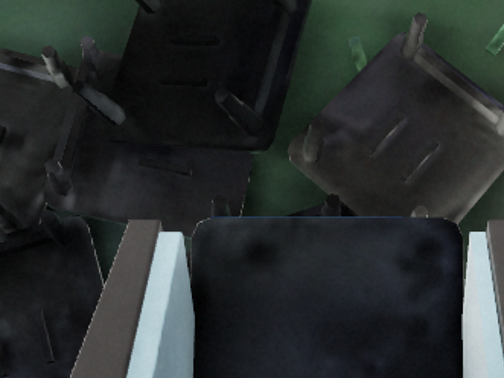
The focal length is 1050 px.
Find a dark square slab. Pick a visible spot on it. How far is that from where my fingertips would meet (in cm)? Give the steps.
Where the fingertips would meet: pixel (326, 306), depth ≈ 15.0 cm
Dark square slab: pixel (463, 137), depth ≈ 24.4 cm
Ahead = object depth - fingertip depth = 24.4 - 15.0 = 9.4 cm
Right of the fingertips ≈ 2.9 cm
Down from the fingertips ≈ -3.3 cm
Distance = √(ahead² + right² + down²) = √(9.4² + 2.9² + (-3.3)²) = 10.4 cm
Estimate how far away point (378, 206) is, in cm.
23.6
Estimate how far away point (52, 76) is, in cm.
24.2
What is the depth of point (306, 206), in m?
0.243
